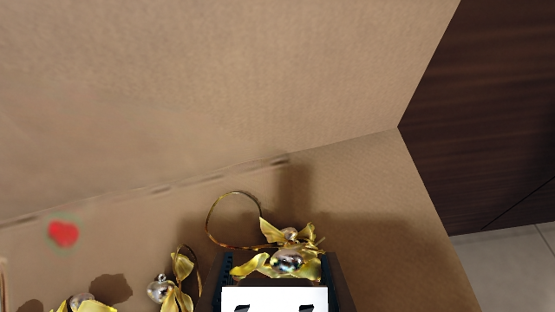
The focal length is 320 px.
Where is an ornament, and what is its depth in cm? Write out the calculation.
Location: (279, 267)
Edges: (242, 264), (320, 265)
Size in the image = sqrt((320 - 242)**2 + (265 - 264)**2) = 78 px
Actual size ~ 4.2 cm
Depth = focal length * actual size / size in the image = 320 * 4.2 / 78 = 17.2 cm
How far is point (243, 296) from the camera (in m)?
0.081
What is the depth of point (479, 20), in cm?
32.7
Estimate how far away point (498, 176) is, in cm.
65.0
